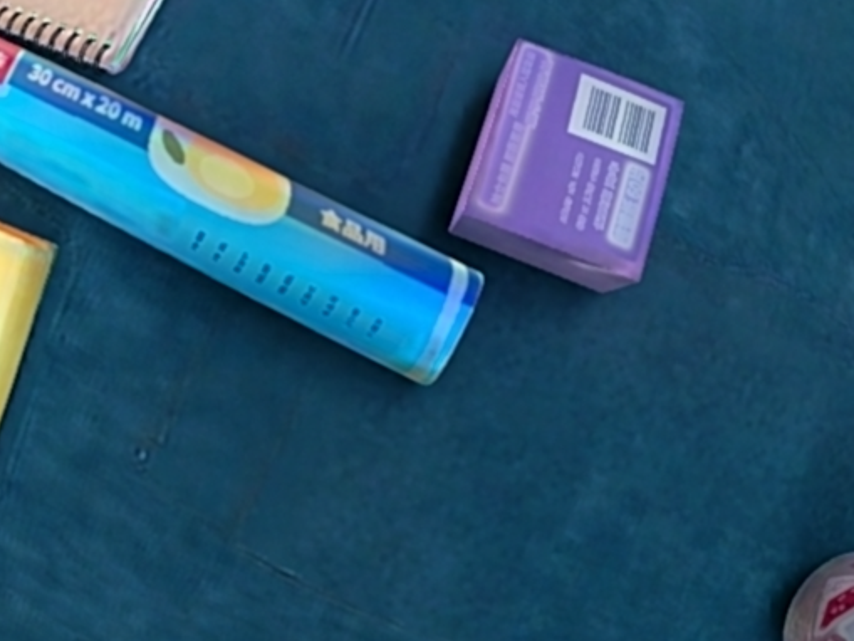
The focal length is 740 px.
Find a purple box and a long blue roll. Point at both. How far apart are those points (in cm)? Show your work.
Purple box: at (522, 192), depth ≈ 25.0 cm
Long blue roll: at (96, 155), depth ≈ 24.7 cm
Gap across the image ≈ 15.1 cm
Depth gap = 25.0 - 24.7 = 0.3 cm
Distance = sqrt(gap across the image^2 + depth gap^2) = sqrt(15.1^2 + 0.3^2) = 15.1 cm
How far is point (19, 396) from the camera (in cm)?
28.3
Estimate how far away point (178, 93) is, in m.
0.296
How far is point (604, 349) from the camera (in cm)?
29.0
